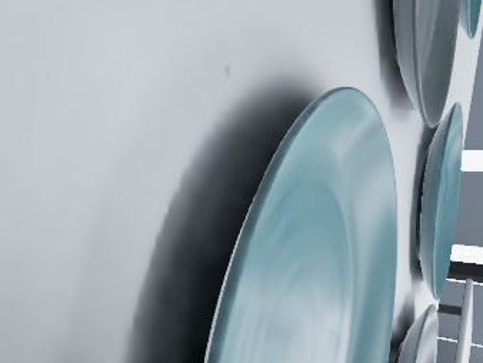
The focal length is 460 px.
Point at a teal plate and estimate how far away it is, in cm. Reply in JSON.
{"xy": [435, 216], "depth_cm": 35.6}
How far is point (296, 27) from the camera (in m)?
0.15
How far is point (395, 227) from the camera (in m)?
0.22
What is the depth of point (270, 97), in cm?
13.9
